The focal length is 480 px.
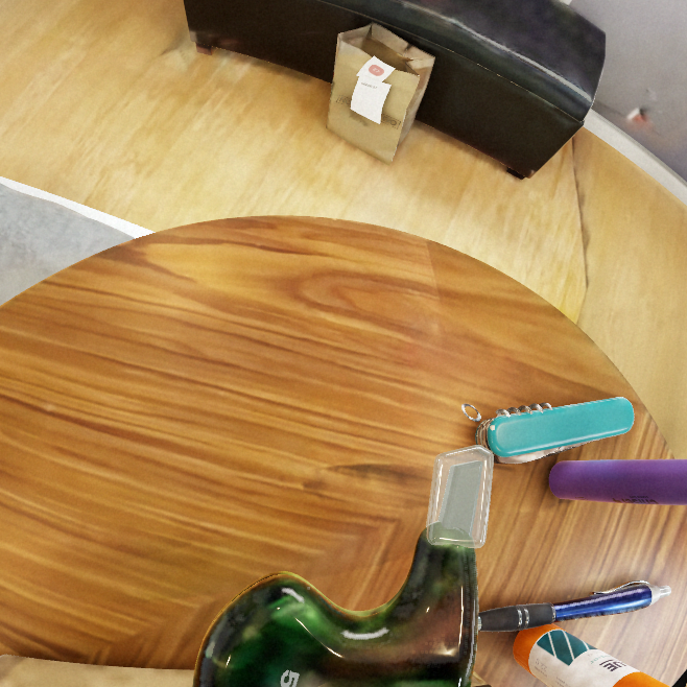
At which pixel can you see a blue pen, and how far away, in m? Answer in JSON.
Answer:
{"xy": [522, 619], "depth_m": 0.189}

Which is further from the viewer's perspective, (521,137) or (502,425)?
(521,137)

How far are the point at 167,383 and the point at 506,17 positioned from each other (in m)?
1.34

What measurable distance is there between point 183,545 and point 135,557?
0.02 meters

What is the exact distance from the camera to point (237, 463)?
7.91 inches

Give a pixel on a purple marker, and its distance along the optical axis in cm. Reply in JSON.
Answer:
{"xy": [673, 473], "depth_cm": 13.8}

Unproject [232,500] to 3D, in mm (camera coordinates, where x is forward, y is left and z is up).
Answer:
(197, 48, -68)

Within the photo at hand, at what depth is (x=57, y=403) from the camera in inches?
7.66

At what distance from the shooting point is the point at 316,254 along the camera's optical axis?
23.0 cm

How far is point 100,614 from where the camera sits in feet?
0.57

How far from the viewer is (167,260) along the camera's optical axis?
21.9 cm

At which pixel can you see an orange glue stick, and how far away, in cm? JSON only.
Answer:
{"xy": [574, 678], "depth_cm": 14.5}

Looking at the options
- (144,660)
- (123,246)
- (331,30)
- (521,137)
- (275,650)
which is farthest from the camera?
(521,137)

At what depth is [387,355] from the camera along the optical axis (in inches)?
8.77

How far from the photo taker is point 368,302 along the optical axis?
228mm

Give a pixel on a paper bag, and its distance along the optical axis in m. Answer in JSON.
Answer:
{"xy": [370, 112], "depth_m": 1.176}

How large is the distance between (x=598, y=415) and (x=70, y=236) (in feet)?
2.56

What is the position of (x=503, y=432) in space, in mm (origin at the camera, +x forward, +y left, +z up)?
(203, -72, -38)

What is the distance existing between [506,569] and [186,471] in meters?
0.16

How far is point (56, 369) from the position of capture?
0.20 metres

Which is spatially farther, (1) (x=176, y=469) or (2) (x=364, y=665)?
(1) (x=176, y=469)
